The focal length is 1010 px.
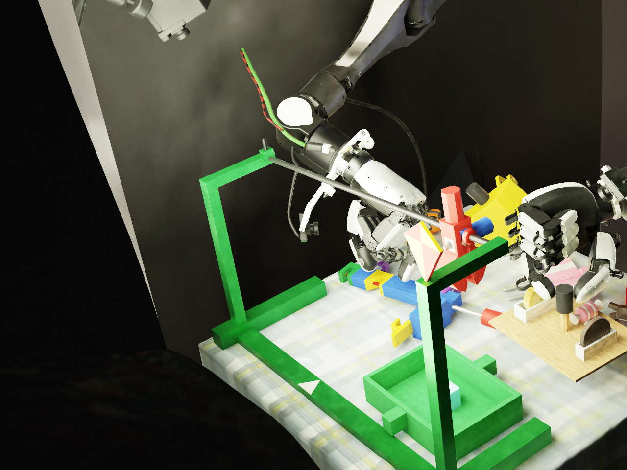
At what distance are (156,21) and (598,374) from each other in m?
0.688

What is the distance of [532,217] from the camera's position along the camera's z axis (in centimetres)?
123.1

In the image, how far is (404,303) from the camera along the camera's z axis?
4.695ft

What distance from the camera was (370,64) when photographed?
1.472 meters

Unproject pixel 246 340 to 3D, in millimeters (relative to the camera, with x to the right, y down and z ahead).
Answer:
(-92, 145, 1387)

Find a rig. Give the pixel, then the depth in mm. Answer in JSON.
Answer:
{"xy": [495, 457], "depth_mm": 1113}

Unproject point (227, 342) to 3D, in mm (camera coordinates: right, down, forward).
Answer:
(-119, 148, 1394)

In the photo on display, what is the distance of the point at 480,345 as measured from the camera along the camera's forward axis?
1324 millimetres

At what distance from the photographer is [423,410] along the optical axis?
1.223 metres

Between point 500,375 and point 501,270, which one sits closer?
point 500,375

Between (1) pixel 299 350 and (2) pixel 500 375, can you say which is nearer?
(2) pixel 500 375

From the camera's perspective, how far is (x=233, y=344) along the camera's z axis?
1403mm

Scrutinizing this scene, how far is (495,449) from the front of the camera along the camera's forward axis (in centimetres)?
112.2

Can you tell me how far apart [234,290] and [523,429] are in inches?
17.28

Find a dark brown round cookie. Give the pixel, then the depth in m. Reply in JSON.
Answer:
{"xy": [599, 330], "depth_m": 1.188}

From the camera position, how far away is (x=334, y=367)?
4.361 feet

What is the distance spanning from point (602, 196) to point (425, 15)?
0.484 metres

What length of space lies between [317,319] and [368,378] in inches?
8.13

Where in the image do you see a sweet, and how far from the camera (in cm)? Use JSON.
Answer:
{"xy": [580, 316], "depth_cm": 124.3}

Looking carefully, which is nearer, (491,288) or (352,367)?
(352,367)
